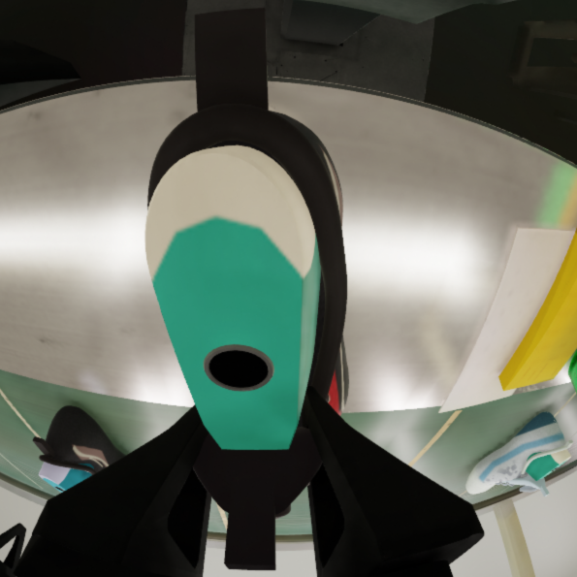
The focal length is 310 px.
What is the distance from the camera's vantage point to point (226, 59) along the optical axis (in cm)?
4.8

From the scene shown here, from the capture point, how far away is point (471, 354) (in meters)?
0.214

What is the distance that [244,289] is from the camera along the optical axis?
47 mm

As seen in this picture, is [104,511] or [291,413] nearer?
[104,511]

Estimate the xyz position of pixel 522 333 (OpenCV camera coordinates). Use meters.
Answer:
(0.195, 0.038, 0.205)

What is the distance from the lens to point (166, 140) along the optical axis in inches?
1.95

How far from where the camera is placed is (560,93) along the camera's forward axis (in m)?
0.521

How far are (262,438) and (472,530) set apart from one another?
55mm

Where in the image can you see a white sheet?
[522, 294]

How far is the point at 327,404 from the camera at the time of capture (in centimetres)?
8.8

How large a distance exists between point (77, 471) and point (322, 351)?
34.5 centimetres

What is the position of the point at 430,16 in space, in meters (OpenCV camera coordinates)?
(0.135, -0.252, 0.188)

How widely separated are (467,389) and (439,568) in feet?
0.862

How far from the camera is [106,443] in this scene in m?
0.303

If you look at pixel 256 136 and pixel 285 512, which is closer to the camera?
pixel 256 136

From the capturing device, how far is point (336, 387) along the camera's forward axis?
12.6cm

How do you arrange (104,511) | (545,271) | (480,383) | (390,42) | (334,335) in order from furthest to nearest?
(390,42)
(480,383)
(545,271)
(334,335)
(104,511)

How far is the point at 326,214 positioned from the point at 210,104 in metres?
0.033
